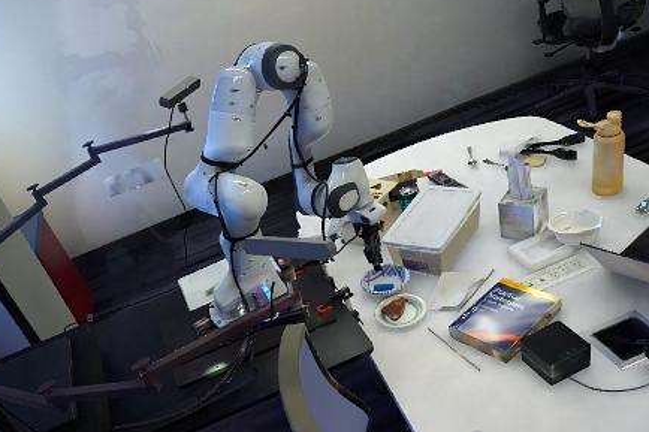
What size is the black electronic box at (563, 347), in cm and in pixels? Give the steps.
True size: about 14.1 cm
Edge pixels: (529, 366), (582, 338)
Size in pixels = sqrt((582 - 529)^2 + (366 - 338)^2) = 60 px
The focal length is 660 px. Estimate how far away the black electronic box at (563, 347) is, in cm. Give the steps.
Depth = focal length * true size / size in pixels = 660 * 14.1 / 60 = 155.1 cm
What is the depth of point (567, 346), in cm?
158.9
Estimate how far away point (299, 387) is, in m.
1.364
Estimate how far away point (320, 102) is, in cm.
163.3
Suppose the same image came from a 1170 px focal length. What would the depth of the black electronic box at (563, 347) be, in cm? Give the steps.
Depth = focal length * true size / size in pixels = 1170 * 14.1 / 60 = 274.9 cm
